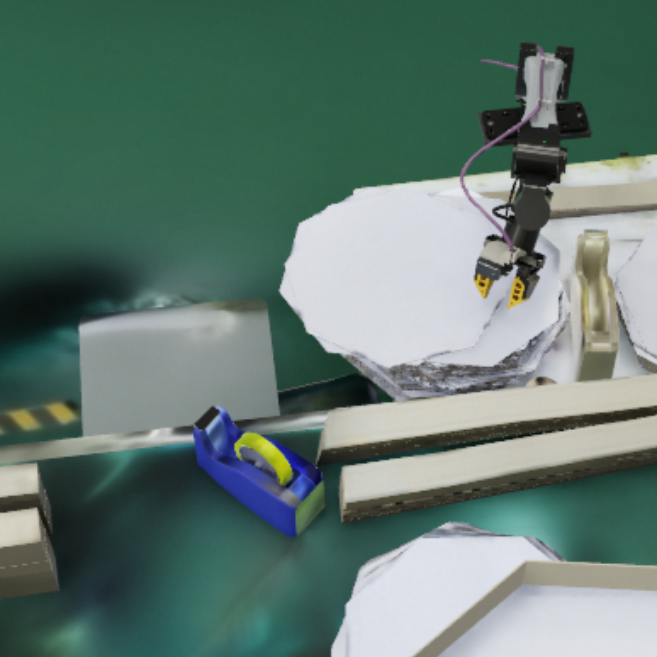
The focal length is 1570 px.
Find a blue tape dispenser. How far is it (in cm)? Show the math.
Location: (267, 464)
Opposite edges: (193, 424), (318, 513)
Size in the image = √((318 − 193)² + (513 − 424)²) = 153 px
Physical size ≈ 22.9 cm
Distance = focal length × physical size ÷ size in the image = 1570 × 22.9 ÷ 153 = 235.0 cm
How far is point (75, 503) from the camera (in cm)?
236.9
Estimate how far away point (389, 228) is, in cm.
272.5
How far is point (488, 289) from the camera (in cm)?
256.3
